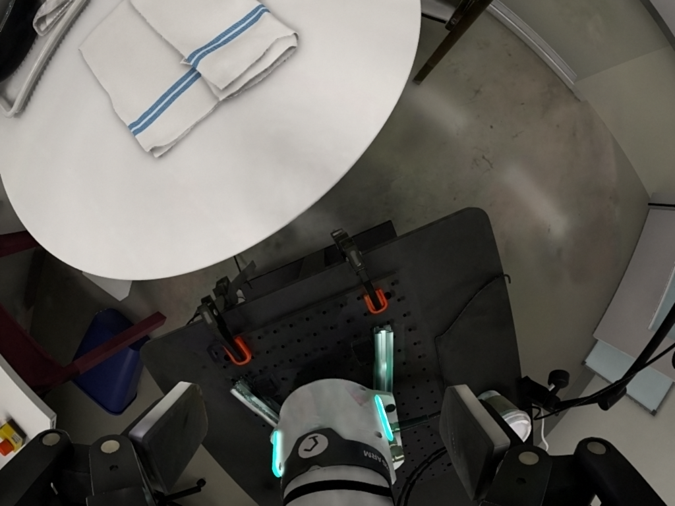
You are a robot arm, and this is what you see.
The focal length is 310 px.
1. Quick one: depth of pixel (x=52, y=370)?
Seen from the camera, pixel (x=52, y=370) lies at a depth of 574 mm.
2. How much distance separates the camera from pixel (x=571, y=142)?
Relative to the camera, pixel (x=571, y=142) sits at a depth of 1151 mm.
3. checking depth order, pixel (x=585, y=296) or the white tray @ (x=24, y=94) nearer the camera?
Measured from the camera, the closer of pixel (x=585, y=296) and the white tray @ (x=24, y=94) is the white tray @ (x=24, y=94).
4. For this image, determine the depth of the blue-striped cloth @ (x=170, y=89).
In this image, the depth of the blue-striped cloth @ (x=170, y=89) is roughly 363 mm.
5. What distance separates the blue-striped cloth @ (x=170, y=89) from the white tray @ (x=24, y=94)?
From the blue-striped cloth @ (x=170, y=89) to the white tray @ (x=24, y=94) it is 372 mm.
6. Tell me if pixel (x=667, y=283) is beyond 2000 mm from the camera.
No.
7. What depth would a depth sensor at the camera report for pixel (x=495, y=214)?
Pixel (x=495, y=214) has a depth from the camera of 1186 mm.
